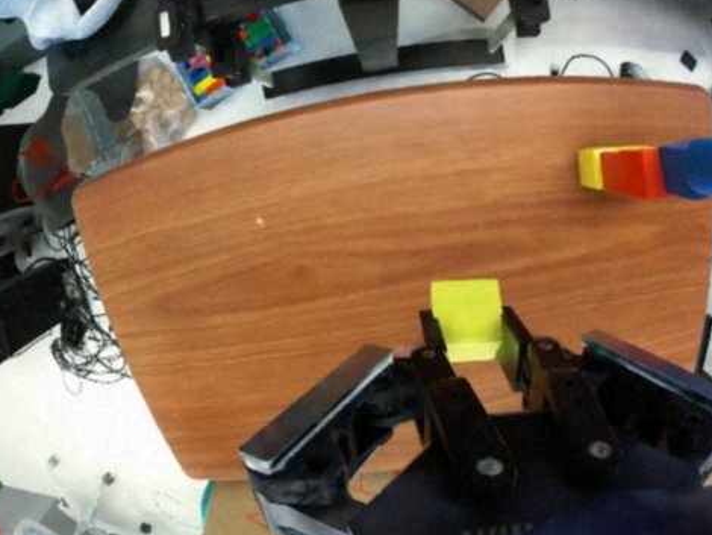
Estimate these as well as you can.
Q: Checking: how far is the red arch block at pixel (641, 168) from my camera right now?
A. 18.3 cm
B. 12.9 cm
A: A. 18.3 cm
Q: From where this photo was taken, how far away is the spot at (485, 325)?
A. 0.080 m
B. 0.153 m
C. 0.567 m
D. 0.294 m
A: B. 0.153 m
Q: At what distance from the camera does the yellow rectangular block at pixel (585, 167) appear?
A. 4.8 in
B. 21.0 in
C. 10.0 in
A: C. 10.0 in
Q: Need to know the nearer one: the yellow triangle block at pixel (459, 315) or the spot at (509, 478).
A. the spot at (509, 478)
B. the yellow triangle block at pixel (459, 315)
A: A. the spot at (509, 478)
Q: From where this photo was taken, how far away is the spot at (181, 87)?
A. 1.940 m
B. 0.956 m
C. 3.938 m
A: B. 0.956 m
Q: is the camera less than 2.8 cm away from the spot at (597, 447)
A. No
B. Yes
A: A. No
